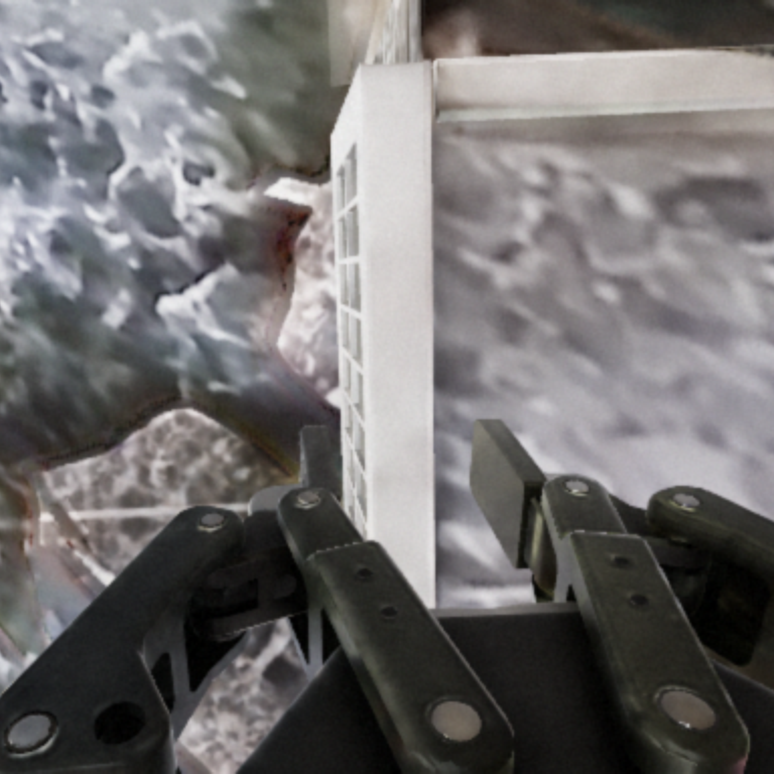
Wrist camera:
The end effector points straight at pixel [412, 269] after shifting 0.006 m to the right and 0.046 m up.
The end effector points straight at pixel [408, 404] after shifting 0.006 m to the right and 0.008 m up.
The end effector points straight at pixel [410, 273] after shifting 0.005 m to the right and 0.045 m up.
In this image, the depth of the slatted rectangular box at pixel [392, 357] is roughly 0.179 m.
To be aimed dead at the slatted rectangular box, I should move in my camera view up.
